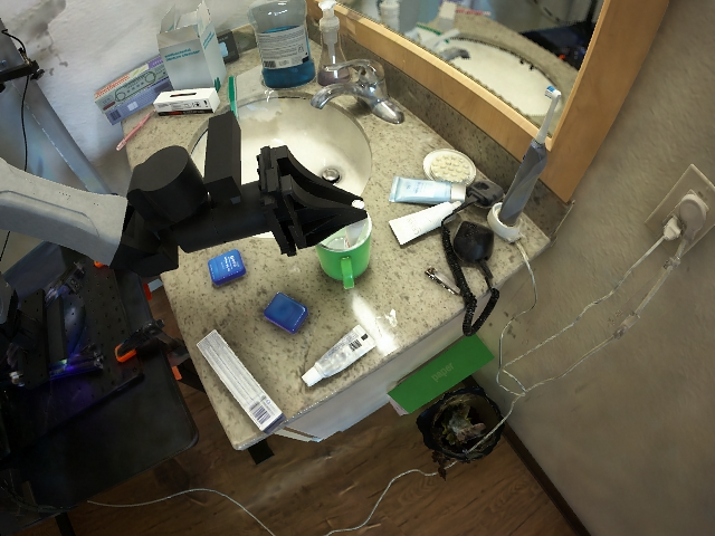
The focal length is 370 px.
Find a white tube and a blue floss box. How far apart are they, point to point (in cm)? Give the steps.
White tube: at (434, 220), depth ≈ 52.7 cm
Blue floss box: at (218, 269), depth ≈ 50.4 cm
Difference in the image plane ≈ 32.0 cm
Depth difference = 52.7 - 50.4 = 2.3 cm
Total distance = √(difference in the image plane² + depth difference²) = √(32.0² + 2.3²) = 32.1 cm
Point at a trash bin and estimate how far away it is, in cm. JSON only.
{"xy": [488, 409], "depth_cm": 102.0}
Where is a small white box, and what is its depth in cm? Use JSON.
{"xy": [193, 99], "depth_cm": 68.7}
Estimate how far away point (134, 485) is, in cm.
106.3
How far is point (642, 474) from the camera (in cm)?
53.5
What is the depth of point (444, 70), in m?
0.537
